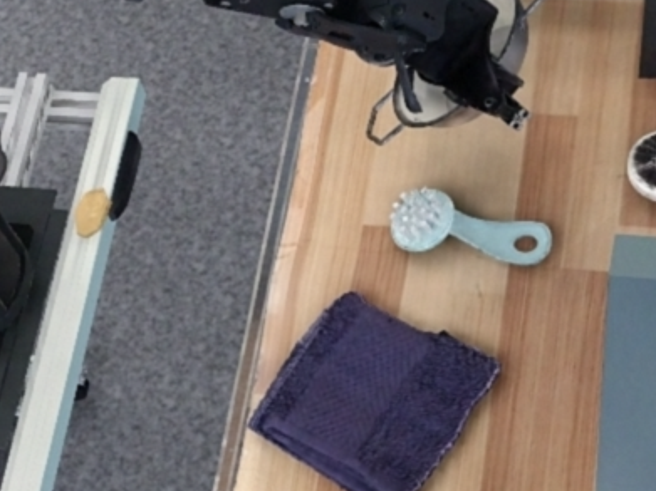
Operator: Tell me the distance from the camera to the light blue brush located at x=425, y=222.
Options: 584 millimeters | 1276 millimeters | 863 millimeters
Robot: 863 millimeters
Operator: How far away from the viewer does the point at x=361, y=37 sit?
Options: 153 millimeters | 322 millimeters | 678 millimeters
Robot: 678 millimeters
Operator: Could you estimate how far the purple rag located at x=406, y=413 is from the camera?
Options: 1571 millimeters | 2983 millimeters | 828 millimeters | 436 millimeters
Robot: 828 millimeters
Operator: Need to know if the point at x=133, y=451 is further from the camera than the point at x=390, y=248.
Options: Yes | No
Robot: Yes
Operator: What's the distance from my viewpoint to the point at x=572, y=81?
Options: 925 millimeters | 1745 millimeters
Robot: 925 millimeters
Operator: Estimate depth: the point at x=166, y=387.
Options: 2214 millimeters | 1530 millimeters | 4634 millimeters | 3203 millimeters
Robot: 1530 millimeters
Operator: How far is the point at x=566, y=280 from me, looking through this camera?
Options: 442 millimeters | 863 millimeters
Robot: 863 millimeters
